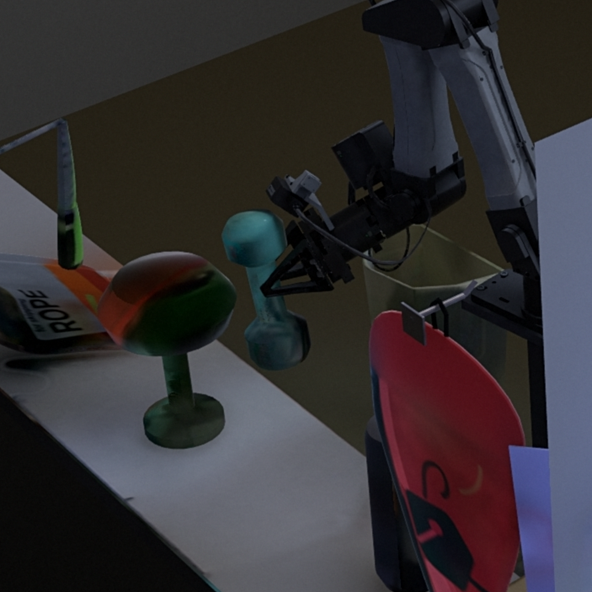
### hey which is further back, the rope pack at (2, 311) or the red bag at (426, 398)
The rope pack

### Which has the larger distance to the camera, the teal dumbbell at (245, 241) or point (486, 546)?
The teal dumbbell at (245, 241)

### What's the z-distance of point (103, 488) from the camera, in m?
Roughly 2.55 metres

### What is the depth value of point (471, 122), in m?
Roughly 2.63 metres

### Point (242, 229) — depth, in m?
Roughly 2.77 metres

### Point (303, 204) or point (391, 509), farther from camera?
Point (303, 204)

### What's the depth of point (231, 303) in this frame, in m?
Roughly 2.53 metres

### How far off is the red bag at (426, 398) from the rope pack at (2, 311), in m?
Roughly 1.00 metres

